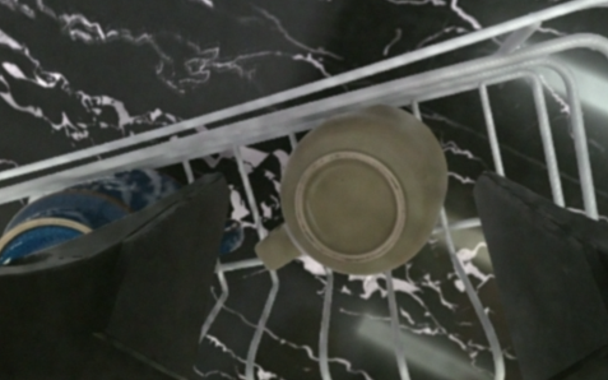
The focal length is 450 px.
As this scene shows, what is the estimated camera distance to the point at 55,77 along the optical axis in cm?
27.0

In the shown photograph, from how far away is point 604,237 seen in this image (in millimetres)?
84

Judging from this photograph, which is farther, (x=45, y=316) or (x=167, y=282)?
(x=167, y=282)

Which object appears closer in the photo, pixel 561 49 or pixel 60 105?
pixel 561 49

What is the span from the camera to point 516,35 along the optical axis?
10.7cm

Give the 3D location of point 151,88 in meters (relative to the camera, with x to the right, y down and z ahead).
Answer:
(-0.084, -0.056, 0.255)

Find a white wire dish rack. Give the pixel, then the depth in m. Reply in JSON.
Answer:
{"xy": [209, 143], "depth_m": 0.194}

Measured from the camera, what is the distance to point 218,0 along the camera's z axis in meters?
0.230

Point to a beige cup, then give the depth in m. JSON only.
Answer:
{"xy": [337, 188], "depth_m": 0.158}

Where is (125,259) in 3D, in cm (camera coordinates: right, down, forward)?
(-3.6, 1.4, 9.6)

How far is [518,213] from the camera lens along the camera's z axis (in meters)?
0.112

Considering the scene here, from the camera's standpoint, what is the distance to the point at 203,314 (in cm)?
13.8

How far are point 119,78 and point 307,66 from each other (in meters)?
0.110

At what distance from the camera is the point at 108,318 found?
8.9 cm

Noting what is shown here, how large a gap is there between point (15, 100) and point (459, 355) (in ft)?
0.980

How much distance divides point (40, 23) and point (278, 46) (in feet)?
0.461

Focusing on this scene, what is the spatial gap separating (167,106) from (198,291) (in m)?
0.150

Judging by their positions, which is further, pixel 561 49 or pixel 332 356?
pixel 332 356

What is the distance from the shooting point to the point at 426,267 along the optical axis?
0.785 feet
